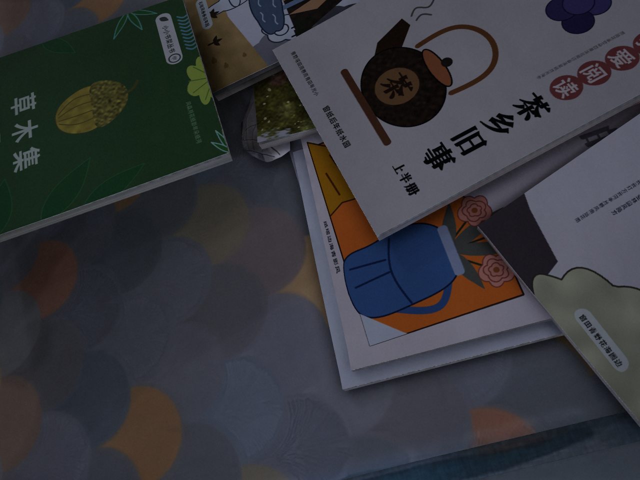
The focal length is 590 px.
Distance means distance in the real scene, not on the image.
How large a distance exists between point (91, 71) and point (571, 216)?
1.061ft

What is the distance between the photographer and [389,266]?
343 mm

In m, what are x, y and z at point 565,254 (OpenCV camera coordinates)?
(0.131, 0.008, 0.312)

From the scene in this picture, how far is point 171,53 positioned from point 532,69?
0.235 m

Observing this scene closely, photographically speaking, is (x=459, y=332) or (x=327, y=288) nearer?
(x=459, y=332)

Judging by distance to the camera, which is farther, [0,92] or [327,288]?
[0,92]

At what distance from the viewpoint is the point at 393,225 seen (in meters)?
0.331

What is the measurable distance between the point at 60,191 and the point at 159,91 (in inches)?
3.58

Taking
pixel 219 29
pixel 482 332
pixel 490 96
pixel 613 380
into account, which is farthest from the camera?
pixel 219 29

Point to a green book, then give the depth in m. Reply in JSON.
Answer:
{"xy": [91, 84], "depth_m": 0.399}

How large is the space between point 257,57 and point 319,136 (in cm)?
7.6

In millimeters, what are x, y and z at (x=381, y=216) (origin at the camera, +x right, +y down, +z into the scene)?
(35, -13, 335)

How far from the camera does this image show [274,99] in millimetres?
407

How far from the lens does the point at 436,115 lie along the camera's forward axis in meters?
0.354

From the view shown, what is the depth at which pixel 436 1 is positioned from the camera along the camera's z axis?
387 millimetres

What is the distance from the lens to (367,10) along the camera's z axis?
39.8 centimetres

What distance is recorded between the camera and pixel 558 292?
0.307m

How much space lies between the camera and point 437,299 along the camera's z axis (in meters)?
0.328
